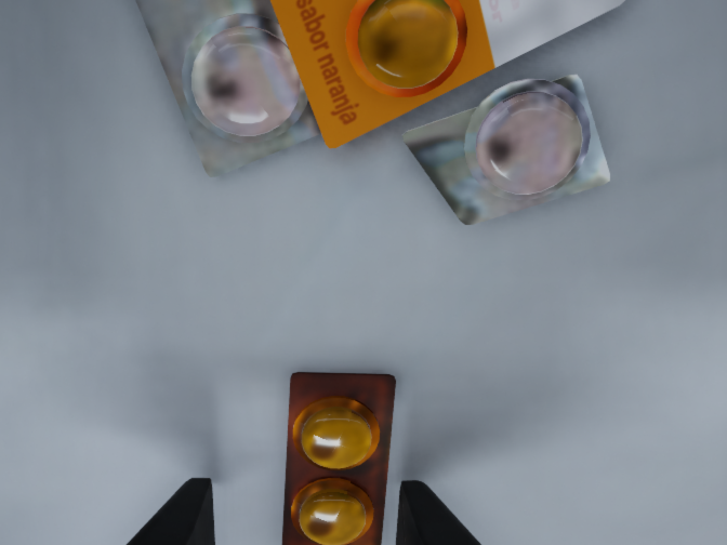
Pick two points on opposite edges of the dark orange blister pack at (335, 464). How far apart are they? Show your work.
Actual size ≈ 1.4 cm
Edges: (285, 462), (388, 467)
Apparent size = sqrt((388 - 285)^2 + (467 - 462)^2) = 103 px
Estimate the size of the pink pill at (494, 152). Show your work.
Actual size ≈ 2.0 cm
Edges: (426, 173), (594, 122)
Apparent size = sqrt((594 - 426)^2 + (173 - 122)^2) = 176 px
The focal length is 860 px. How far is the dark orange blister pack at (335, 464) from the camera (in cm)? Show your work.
Distance from the camera = focal length * actual size / apparent size = 860 * 1.4 / 103 = 11.7 cm
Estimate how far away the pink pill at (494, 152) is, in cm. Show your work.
Distance from the camera = focal length * actual size / apparent size = 860 * 2.0 / 176 = 9.8 cm
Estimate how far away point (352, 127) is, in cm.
9.5
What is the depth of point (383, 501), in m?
0.123
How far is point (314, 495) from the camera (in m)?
0.120
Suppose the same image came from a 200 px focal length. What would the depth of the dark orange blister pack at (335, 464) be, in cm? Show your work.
Distance from the camera = focal length * actual size / apparent size = 200 * 1.4 / 103 = 2.7 cm
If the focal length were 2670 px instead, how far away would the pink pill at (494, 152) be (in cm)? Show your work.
Distance from the camera = focal length * actual size / apparent size = 2670 * 2.0 / 176 = 30.3 cm
